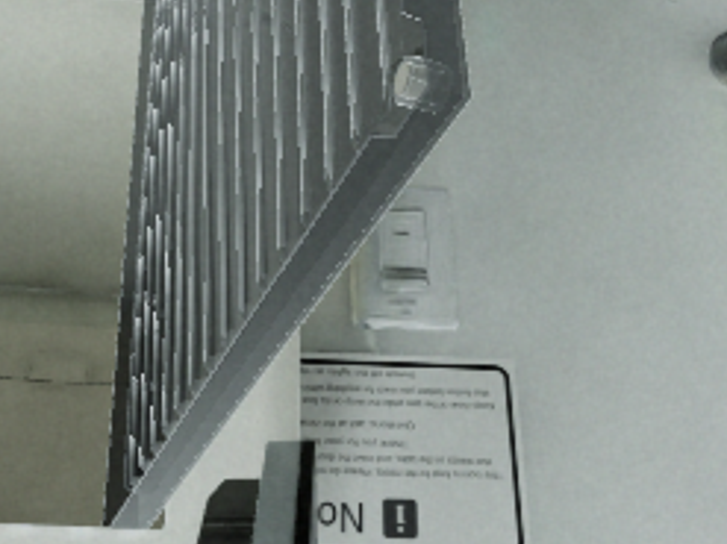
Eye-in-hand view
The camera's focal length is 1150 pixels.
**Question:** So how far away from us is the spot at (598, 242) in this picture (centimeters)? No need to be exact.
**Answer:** 83 cm

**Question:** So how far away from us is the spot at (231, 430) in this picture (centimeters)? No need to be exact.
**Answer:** 31 cm

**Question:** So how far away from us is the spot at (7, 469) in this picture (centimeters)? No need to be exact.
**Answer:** 59 cm

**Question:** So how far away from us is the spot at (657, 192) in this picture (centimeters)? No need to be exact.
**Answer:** 86 cm

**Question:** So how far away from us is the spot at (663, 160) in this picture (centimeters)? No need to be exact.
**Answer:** 88 cm

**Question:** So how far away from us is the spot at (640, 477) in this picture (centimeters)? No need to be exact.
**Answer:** 74 cm

